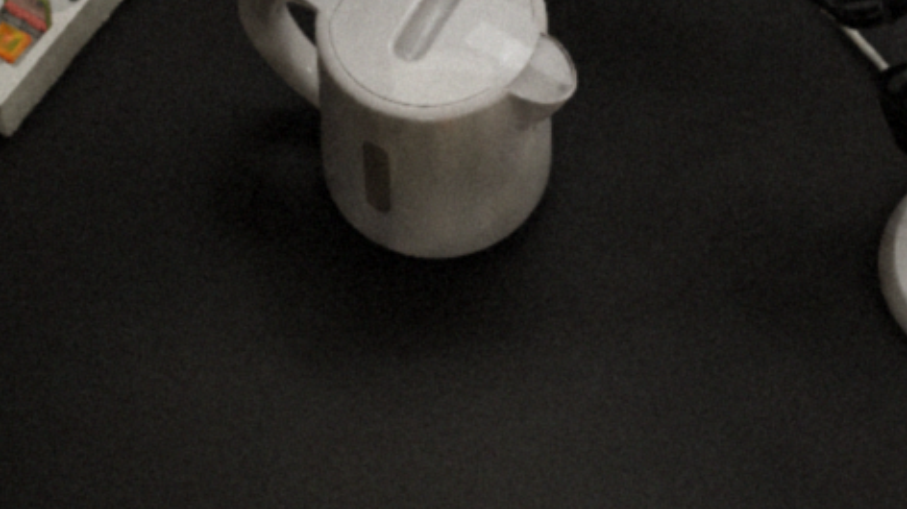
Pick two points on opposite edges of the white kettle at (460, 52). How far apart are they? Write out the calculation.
Physical size: about 14.3 cm
Edges: (321, 125), (545, 8)
Apparent size = sqrt((545 - 321)^2 + (125 - 8)^2) = 253 px
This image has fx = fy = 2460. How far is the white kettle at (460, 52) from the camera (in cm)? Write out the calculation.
Depth = focal length * physical size / apparent size = 2460 * 14.3 / 253 = 139.0 cm
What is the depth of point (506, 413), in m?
1.36
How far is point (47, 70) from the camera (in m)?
1.45
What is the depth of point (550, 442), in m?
1.35
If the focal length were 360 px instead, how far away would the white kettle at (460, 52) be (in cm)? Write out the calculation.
Depth = focal length * physical size / apparent size = 360 * 14.3 / 253 = 20.3 cm
